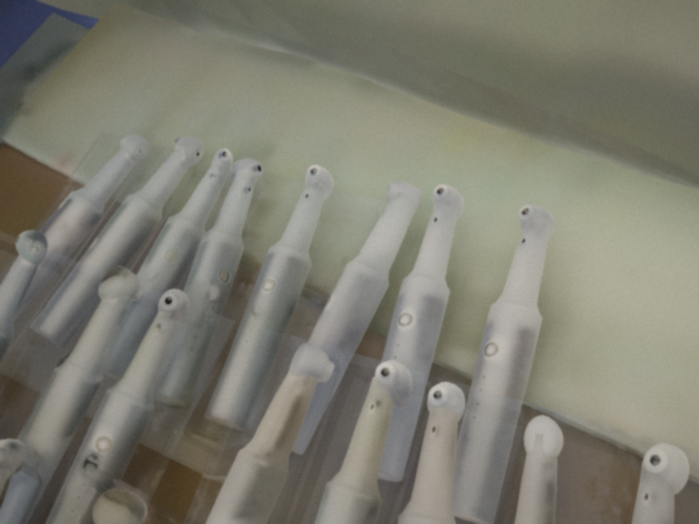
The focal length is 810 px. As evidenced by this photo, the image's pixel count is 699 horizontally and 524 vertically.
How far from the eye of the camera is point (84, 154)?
73.5cm

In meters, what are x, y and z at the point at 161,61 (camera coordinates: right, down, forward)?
(-0.182, -0.194, 0.783)

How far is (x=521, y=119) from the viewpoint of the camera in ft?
1.904

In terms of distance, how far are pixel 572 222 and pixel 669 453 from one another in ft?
0.661

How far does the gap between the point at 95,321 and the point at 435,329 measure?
22.2 centimetres

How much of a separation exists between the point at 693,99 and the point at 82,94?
1.826ft

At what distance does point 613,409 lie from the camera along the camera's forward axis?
1.520ft

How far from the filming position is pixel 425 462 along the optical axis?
0.422m

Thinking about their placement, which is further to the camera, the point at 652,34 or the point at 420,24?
the point at 420,24

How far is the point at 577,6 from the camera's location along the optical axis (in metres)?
0.587

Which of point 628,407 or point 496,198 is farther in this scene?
point 496,198

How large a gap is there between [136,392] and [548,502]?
25.3 cm

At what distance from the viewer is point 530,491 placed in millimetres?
398

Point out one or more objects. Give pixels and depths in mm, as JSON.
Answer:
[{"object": "white cylindrical handle", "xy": [358, 487], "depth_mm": 427}]

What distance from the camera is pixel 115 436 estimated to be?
49.0cm

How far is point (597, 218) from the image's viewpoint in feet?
1.783

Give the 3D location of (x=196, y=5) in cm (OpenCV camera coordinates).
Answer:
(-14.8, -24.8, 78.3)

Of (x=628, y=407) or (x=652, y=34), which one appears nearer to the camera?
(x=628, y=407)
